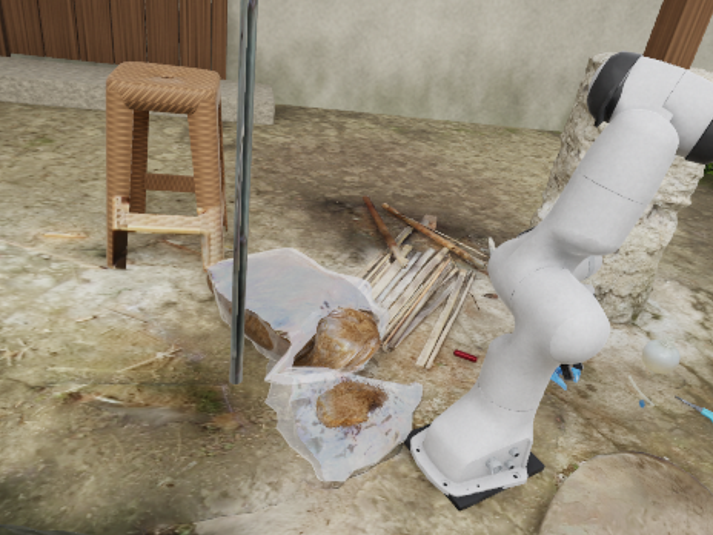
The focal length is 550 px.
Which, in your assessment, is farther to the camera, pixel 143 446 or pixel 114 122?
pixel 114 122

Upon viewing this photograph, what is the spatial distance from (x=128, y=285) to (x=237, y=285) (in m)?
0.480

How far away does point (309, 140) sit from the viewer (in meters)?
2.481

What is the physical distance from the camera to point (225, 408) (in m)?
1.025

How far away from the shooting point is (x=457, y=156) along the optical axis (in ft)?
8.520

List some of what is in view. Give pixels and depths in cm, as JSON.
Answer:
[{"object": "wooden stick", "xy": [374, 211], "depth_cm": 184.0}, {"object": "woven stool", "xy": [168, 82], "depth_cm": 125.5}, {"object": "wooden slat", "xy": [406, 283], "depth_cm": 149.1}, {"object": "clear bag", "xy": [369, 441], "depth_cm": 93.9}]

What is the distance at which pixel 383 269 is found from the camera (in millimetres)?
1535

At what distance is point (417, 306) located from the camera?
1.392m

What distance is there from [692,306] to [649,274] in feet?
1.053

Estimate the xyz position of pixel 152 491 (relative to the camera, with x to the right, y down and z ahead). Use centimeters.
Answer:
(-30.7, 33.7, 83.7)

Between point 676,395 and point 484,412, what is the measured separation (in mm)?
604

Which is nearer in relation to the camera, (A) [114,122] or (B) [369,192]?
(A) [114,122]

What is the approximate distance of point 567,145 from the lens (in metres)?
1.441

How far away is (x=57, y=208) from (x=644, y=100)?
152.4 centimetres

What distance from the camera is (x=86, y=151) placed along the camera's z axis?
2007 millimetres

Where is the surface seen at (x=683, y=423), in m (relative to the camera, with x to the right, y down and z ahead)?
(0.699, 0.334, 1.158)

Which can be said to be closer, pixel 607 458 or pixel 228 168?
pixel 607 458

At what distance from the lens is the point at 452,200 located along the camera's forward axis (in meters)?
2.092
